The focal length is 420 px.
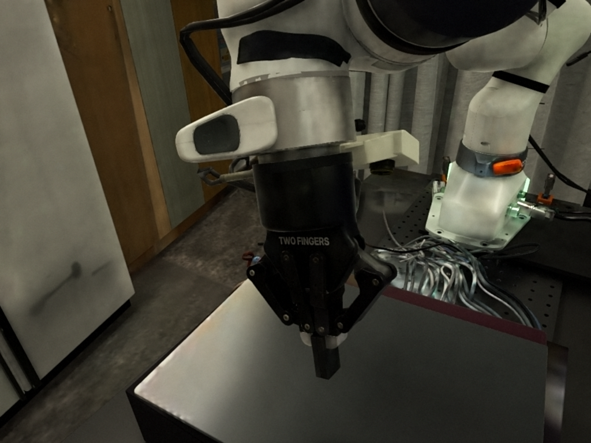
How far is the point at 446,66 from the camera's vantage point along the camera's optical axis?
50.37 inches

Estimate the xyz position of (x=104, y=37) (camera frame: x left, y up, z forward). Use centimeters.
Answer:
(72.5, 69.8, 158.9)

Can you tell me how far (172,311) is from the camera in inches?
72.18

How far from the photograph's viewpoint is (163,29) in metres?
1.86

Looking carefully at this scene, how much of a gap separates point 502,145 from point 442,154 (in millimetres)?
674

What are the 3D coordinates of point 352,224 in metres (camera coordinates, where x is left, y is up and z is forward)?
(-0.042, -0.002, 0.304)

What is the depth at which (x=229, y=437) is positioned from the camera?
35.2 cm

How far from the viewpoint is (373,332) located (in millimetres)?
451

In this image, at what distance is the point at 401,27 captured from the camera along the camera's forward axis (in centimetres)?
23.7

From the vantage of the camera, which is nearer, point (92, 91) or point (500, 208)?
point (500, 208)

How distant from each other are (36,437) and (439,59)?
68.22 inches

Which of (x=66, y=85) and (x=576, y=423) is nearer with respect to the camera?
(x=576, y=423)

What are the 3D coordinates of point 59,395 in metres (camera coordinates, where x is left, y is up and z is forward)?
(0.843, -0.622, 1.495)

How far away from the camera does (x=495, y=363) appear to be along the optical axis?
410 millimetres

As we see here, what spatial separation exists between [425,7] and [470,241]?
605 mm

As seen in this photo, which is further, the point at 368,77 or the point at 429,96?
the point at 368,77

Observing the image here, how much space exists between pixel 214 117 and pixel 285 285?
0.512 ft

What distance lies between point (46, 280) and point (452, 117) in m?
1.40

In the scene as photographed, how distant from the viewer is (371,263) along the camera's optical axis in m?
0.30

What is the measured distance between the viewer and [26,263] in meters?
1.31

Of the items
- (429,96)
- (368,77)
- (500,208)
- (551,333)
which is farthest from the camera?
(368,77)

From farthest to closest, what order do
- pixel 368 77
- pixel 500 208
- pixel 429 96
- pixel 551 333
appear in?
pixel 368 77 > pixel 429 96 > pixel 500 208 > pixel 551 333

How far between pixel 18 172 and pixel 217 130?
123.6 centimetres
